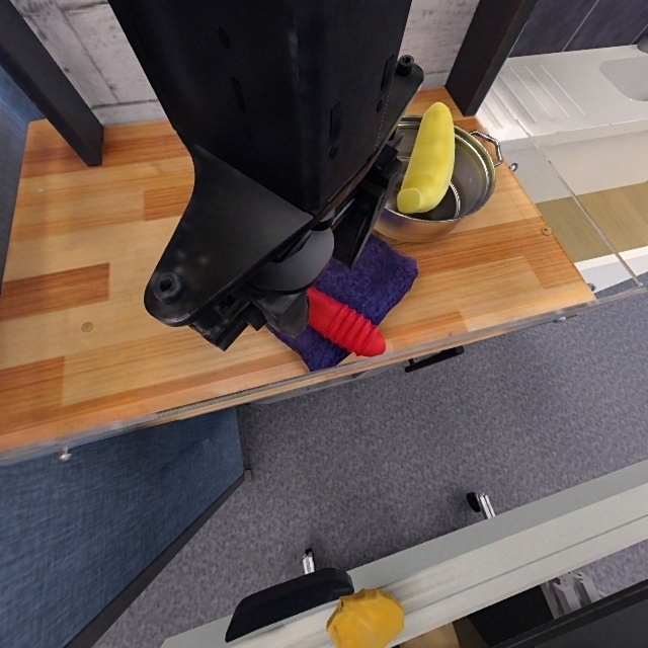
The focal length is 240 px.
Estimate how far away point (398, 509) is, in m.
0.64
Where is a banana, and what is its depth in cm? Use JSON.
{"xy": [426, 156], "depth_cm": 16.8}
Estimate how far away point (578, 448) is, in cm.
70.6
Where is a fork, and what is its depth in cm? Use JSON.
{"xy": [346, 321], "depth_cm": 13.7}
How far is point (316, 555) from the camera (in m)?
0.60
